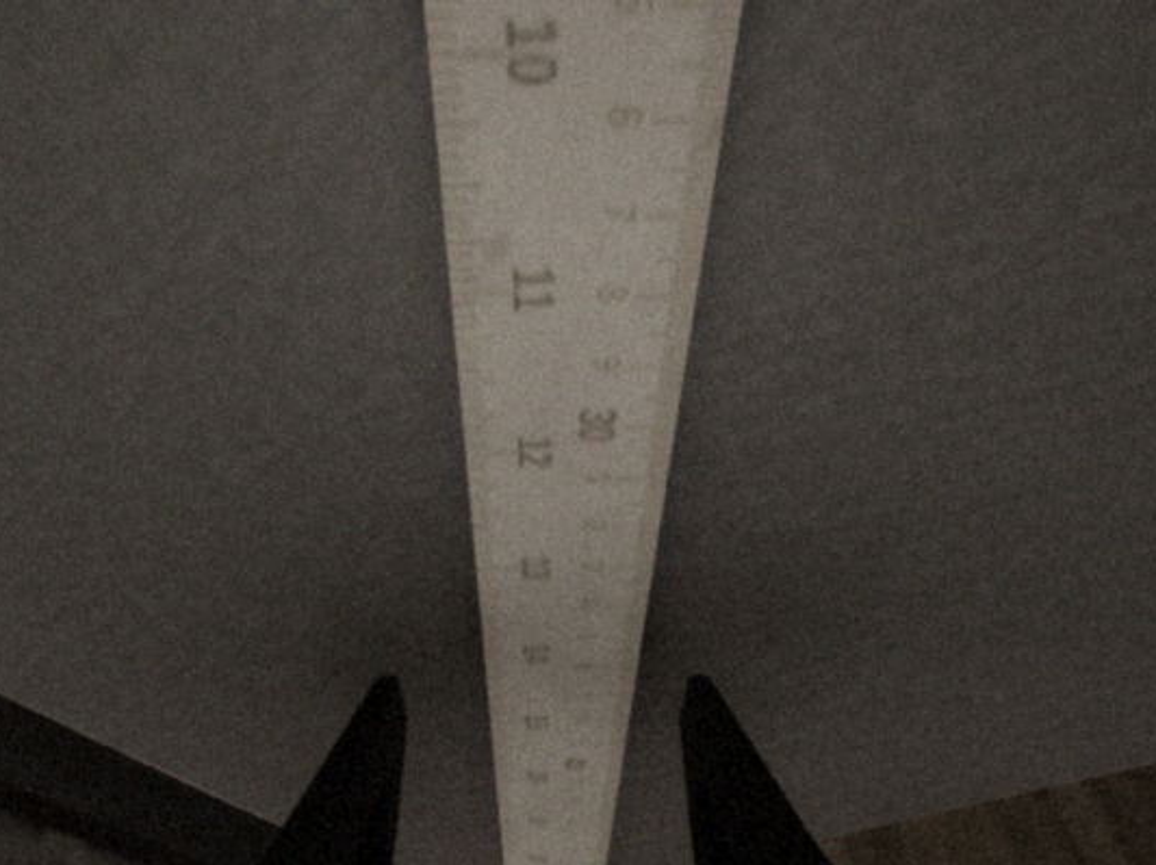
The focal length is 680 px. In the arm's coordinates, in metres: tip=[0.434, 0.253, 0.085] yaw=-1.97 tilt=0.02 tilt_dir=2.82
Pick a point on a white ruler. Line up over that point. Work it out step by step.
White ruler: pixel (582, 189)
Where the gripper would land: (543, 631)
Offset right in the image ≈ 0.004 m
Offset up in the image ≈ 0.081 m
Image right, in the arm's axes = (cos(yaw), sin(yaw)) = (cos(-1.97), sin(-1.97)) = (-0.389, -0.921)
Image up, in the arm's axes = (-sin(yaw), cos(yaw)) = (0.921, -0.389)
Move = offset right × image right + offset up × image up = 0.004 × (-0.389, -0.921) + 0.081 × (0.921, -0.389) = (0.073, -0.035) m
Target = tip + move = (0.434, 0.253) + (0.073, -0.035) = (0.507, 0.218) m
Length of the move = √(0.073² + (-0.035)²) = 0.081 m
Lined up before moving (within 0.02 m)? 0.081 ≥ 0.02, so no
